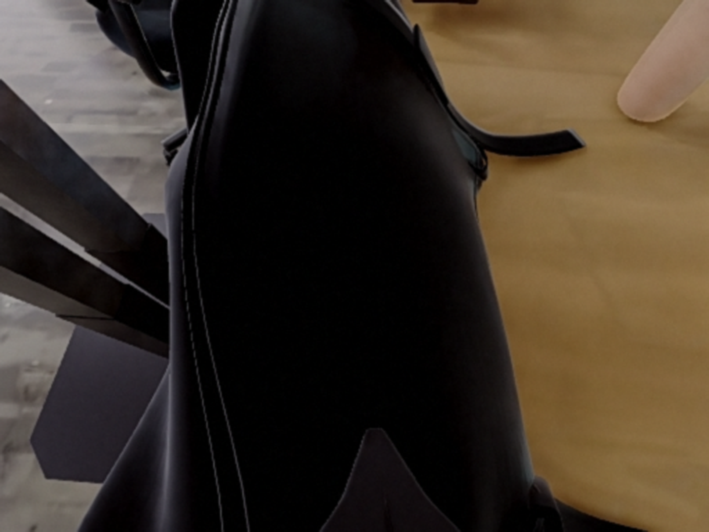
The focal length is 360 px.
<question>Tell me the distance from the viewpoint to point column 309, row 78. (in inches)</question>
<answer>It's about 6.3 in away.</answer>
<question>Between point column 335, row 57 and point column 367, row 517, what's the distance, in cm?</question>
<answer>I'd say 19.4 cm.</answer>
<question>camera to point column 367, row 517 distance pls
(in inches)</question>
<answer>2.2 in.</answer>
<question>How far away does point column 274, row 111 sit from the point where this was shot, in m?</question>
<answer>Approximately 0.137 m.</answer>
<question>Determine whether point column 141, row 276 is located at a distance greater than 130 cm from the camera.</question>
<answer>No</answer>
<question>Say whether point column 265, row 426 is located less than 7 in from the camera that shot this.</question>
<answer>Yes</answer>
